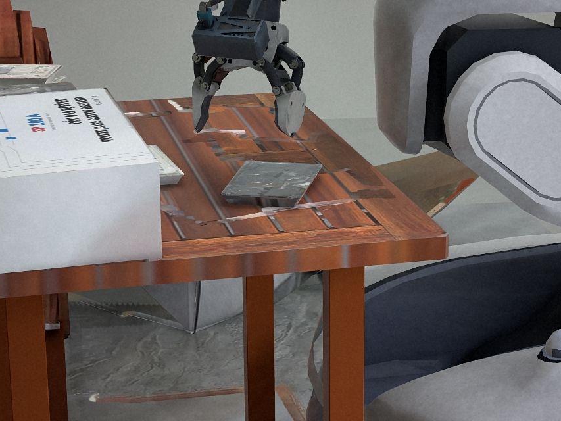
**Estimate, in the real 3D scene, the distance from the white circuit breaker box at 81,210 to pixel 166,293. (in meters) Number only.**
1.38

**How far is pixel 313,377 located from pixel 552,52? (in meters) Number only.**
0.49

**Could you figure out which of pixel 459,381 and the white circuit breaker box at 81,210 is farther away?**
pixel 459,381

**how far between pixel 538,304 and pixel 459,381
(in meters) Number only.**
0.37

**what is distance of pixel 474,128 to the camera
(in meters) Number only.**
1.62

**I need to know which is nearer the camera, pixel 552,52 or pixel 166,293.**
pixel 552,52

